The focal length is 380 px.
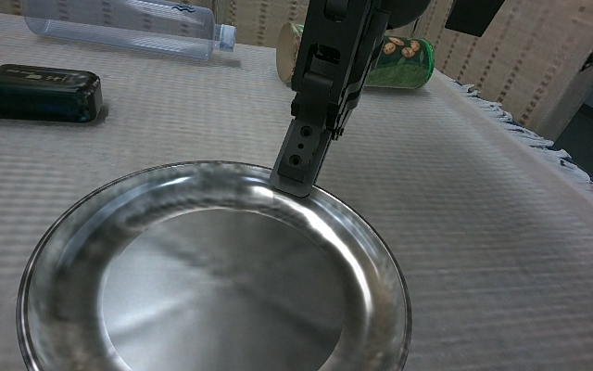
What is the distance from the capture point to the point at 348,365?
0.14 meters

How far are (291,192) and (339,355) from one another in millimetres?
83

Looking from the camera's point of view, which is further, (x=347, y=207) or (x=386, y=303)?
(x=347, y=207)

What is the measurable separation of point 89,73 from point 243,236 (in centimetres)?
24.0

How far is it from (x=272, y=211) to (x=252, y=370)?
0.09 meters

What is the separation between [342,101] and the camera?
19.1 cm

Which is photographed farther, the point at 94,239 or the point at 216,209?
the point at 216,209

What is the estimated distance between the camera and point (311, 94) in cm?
18.0

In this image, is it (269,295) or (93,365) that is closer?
(93,365)

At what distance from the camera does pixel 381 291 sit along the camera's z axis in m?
0.16

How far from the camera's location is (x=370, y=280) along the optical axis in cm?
16.8

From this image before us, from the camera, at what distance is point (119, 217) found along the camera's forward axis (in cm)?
16.8

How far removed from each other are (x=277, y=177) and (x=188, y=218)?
0.160 ft

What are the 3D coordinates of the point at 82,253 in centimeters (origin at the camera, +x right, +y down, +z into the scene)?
(-8.4, 2.7, 14.8)

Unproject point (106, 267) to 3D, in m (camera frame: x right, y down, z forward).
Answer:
(-0.075, 0.032, 0.148)

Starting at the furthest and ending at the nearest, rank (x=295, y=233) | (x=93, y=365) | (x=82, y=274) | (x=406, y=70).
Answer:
(x=406, y=70) > (x=295, y=233) > (x=82, y=274) > (x=93, y=365)

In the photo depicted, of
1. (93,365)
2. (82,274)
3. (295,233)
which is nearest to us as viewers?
(93,365)

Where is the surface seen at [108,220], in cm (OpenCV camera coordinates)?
(-8.2, 1.5, 16.4)

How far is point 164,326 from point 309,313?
5.5 cm

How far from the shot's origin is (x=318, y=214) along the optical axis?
0.20 m

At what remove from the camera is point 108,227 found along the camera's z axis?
162 mm

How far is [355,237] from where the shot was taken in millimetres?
185

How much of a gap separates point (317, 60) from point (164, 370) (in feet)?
0.51
